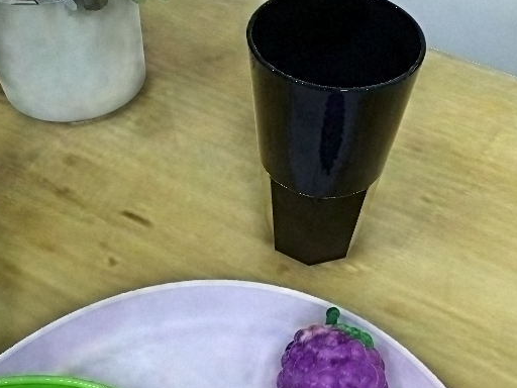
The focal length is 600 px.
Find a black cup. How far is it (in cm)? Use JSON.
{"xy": [353, 111], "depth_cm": 22.9}
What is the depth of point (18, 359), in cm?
25.7
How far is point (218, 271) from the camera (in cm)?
31.4
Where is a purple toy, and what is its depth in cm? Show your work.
Location: (351, 381)
Opposite edges: (275, 381), (387, 381)
Size in the image = 387 − 275 = 112 px
True size ≈ 4.6 cm
Distance from the camera = focal length × true size / size in the image = 600 × 4.6 / 112 = 24.6 cm
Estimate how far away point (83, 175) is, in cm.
35.4
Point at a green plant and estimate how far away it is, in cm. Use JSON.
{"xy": [60, 2], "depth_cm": 31.9}
